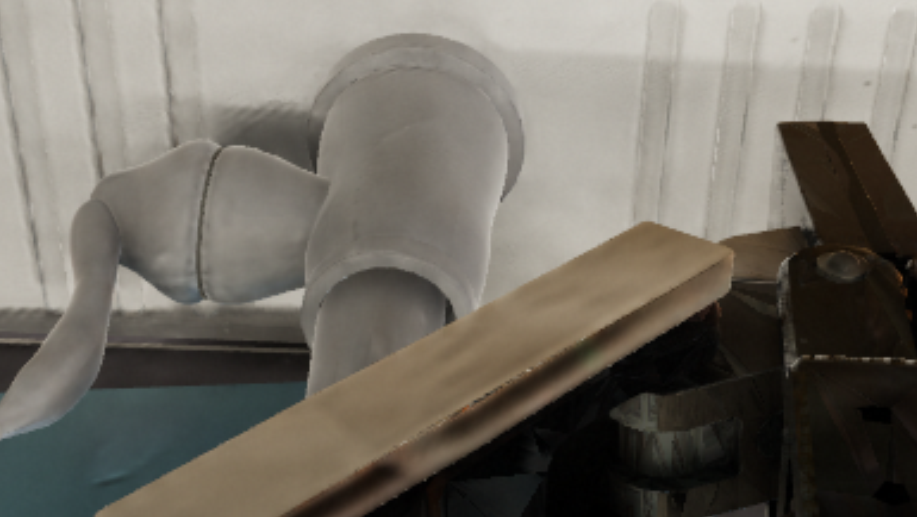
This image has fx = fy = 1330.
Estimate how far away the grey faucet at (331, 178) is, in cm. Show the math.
Real size ≈ 5.5 cm
Opposite edges: (231, 147), (490, 228)
Size in the image = √((490 − 231)² + (228 − 147)²) = 271 px
Distance = focal length × real size ÷ size in the image = 1330 × 5.5 ÷ 271 = 27.0 cm
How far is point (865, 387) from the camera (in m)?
0.100
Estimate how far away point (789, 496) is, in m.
0.104
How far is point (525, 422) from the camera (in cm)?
10.3
